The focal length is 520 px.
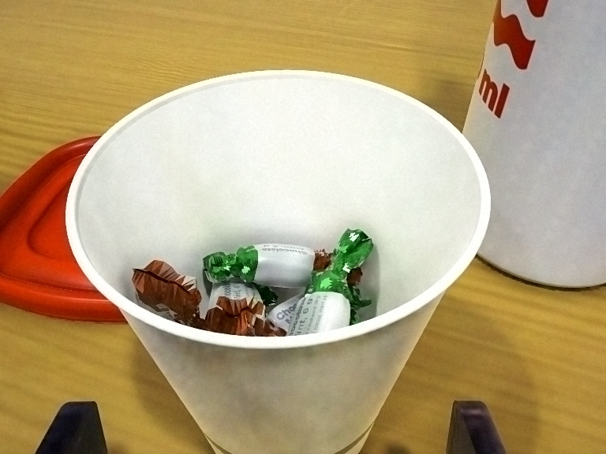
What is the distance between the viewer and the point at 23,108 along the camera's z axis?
12.85 inches

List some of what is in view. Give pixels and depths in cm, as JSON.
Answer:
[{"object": "wrapped mint", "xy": [270, 260], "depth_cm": 15.7}, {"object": "wrapped candy", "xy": [326, 286], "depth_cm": 15.2}]

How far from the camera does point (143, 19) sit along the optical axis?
41.7cm

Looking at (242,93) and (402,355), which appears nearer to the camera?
(402,355)

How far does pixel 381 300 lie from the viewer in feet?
0.56

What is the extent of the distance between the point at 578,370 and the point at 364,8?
1.098ft

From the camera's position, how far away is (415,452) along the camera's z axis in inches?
6.98

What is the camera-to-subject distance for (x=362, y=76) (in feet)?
1.16

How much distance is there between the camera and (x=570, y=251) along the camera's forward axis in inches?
8.16

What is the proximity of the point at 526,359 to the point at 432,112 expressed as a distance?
121mm

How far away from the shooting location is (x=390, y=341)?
0.10 m

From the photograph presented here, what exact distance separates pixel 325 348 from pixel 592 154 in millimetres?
136

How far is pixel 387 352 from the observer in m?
0.10

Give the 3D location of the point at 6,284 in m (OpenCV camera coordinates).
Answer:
(-0.122, 0.023, 0.215)

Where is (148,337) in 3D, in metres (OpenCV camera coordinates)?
(-0.030, 0.021, 0.100)

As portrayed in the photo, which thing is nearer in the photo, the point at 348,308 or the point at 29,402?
the point at 348,308

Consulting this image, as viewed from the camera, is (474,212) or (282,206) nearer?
(474,212)

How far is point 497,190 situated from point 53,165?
220 mm
